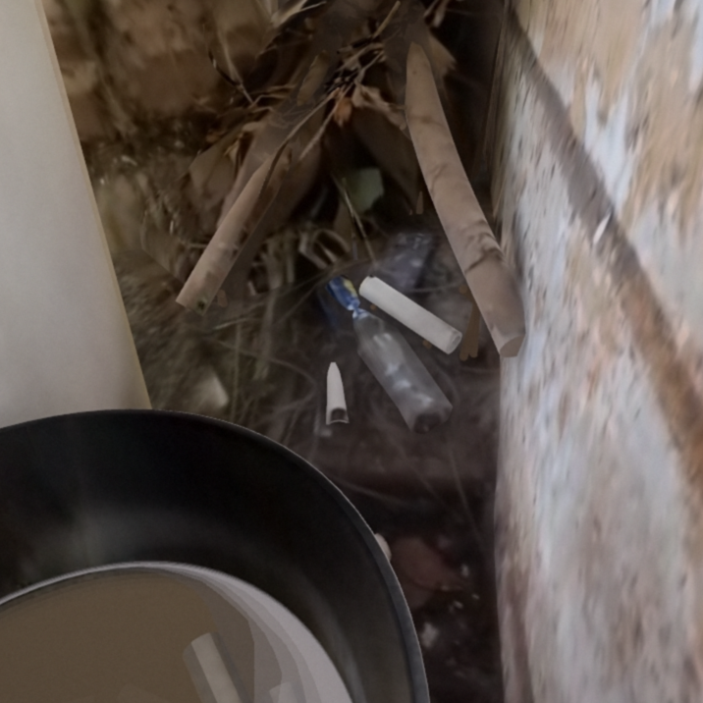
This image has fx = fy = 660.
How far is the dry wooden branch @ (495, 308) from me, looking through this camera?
Approximately 15.3 in.

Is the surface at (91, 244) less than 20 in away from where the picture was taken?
Yes.

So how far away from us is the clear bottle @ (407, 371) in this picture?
That's 17.6 in.

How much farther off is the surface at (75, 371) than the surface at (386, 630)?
About 4.1 in.

